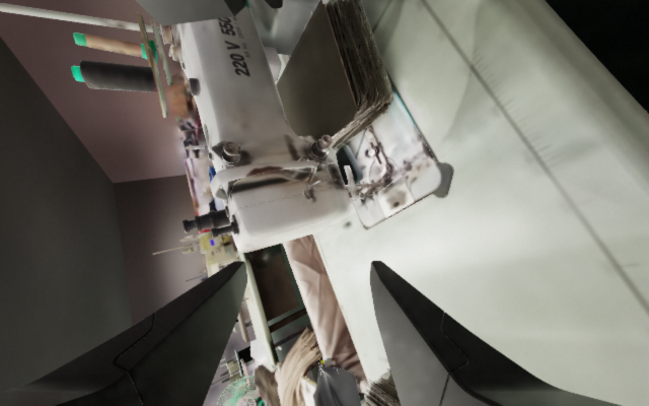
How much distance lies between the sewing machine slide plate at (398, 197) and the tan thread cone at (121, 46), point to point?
0.682 metres.
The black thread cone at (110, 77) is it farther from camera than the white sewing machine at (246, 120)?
Yes.
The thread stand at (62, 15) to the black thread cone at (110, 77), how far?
0.273 metres.
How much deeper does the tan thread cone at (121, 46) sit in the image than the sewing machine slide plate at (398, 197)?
0.183 metres.
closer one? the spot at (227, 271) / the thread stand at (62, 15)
The spot at (227, 271).
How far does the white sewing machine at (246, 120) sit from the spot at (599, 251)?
0.323 metres.
